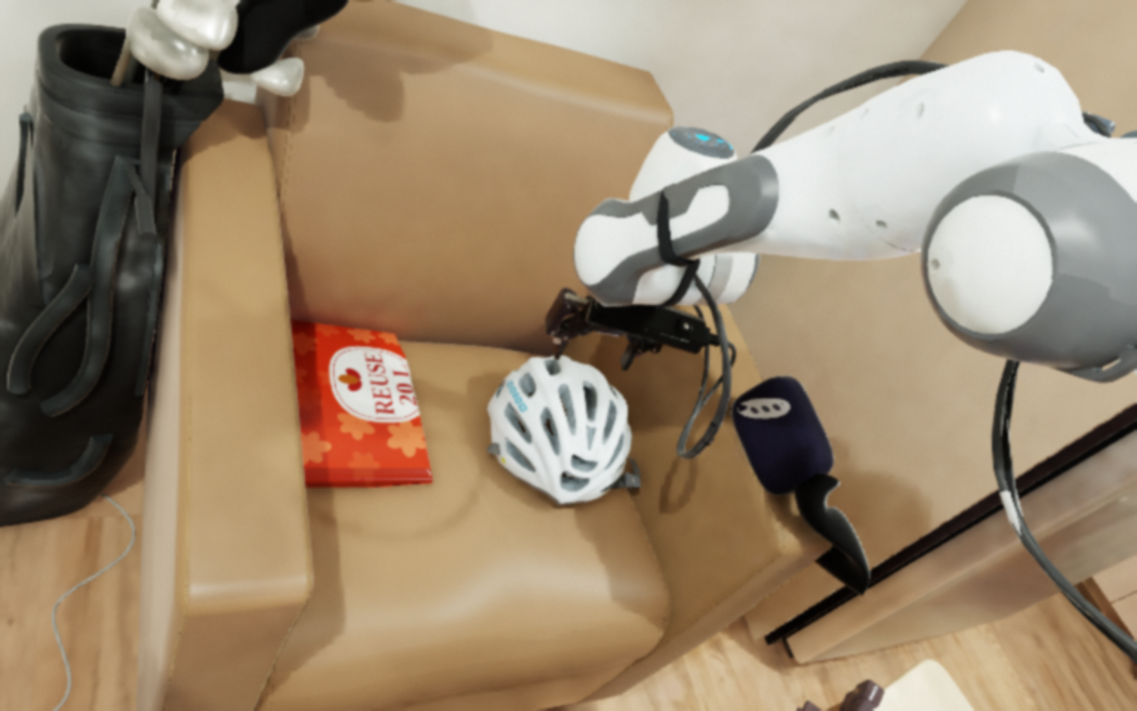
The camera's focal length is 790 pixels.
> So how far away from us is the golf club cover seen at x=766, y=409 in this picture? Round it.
Around 100 cm.
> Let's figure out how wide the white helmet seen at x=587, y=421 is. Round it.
Around 19 cm.
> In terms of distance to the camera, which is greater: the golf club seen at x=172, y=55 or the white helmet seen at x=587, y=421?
The white helmet.
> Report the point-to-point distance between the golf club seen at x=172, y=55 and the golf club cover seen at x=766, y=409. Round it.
Around 77 cm.
